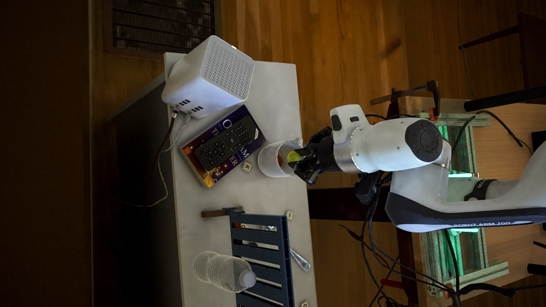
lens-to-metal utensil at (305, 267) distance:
107 cm.
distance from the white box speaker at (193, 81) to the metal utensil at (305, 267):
57 cm.
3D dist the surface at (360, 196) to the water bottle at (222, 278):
31 cm.
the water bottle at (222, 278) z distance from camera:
79 cm.
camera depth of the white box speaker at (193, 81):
76 cm.
